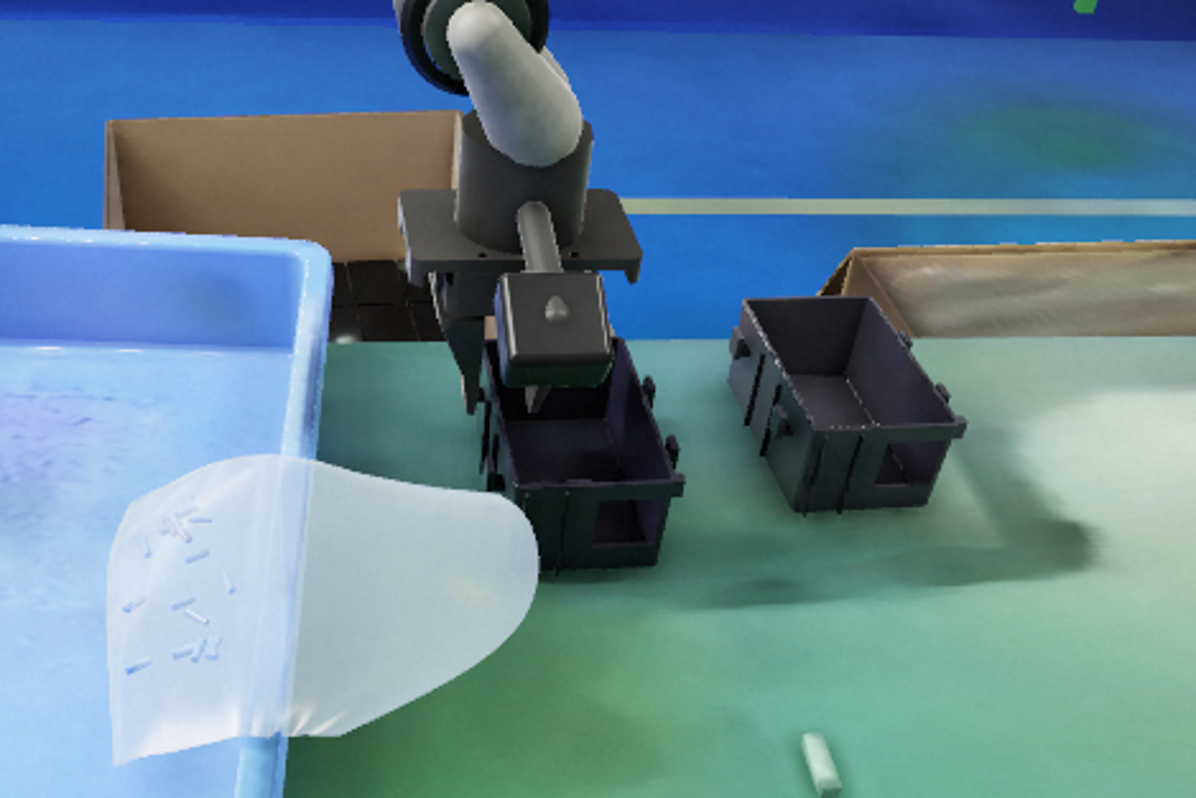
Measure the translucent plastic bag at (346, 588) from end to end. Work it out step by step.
Actual size ~ 18.1 cm
Edge pixels: (107, 621), (537, 562)
Apparent size = sqrt((537 - 107)**2 + (621 - 562)**2) = 434 px
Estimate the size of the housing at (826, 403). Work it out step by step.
Actual size ~ 11.4 cm
Edge pixels: (739, 410), (950, 395)
Apparent size = sqrt((950 - 739)**2 + (410 - 395)**2) = 212 px
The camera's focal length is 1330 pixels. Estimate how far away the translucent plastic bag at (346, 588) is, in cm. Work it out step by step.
Depth = focal length * actual size / apparent size = 1330 * 18.1 / 434 = 55.5 cm
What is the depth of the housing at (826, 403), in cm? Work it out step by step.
Depth = focal length * actual size / apparent size = 1330 * 11.4 / 212 = 71.5 cm
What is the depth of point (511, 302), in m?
0.518
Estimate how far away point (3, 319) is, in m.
0.753
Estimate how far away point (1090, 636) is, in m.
0.639
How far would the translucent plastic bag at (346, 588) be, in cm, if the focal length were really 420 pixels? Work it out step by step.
Depth = focal length * actual size / apparent size = 420 * 18.1 / 434 = 17.5 cm
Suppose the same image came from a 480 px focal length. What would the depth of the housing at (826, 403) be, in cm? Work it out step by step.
Depth = focal length * actual size / apparent size = 480 * 11.4 / 212 = 25.8 cm
